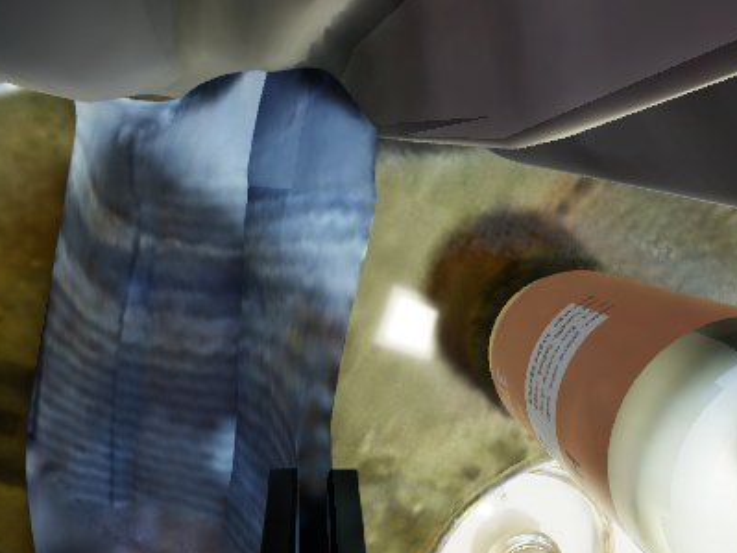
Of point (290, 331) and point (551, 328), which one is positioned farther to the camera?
point (551, 328)

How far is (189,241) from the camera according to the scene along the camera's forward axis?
0.697 feet

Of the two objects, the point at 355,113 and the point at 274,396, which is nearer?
the point at 355,113

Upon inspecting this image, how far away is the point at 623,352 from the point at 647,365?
11 mm

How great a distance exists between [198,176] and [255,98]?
3.2cm

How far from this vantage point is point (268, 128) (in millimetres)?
196

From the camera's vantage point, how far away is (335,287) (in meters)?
0.156

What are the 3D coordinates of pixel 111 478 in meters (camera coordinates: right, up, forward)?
(-0.099, -0.077, 0.235)

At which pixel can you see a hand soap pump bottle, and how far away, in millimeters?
(580, 367), 175 millimeters

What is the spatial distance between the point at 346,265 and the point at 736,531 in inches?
3.87

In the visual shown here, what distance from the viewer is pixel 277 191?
18.5 centimetres

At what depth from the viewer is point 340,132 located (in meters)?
0.161

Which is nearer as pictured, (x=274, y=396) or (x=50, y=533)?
(x=274, y=396)

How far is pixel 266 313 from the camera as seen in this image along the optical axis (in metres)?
0.196

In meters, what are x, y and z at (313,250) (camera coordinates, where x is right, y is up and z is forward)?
(-0.015, 0.007, 0.167)

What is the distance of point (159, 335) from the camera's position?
22.3 cm

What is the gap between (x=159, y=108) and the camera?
8.73 inches

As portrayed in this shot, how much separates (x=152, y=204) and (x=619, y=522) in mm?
168
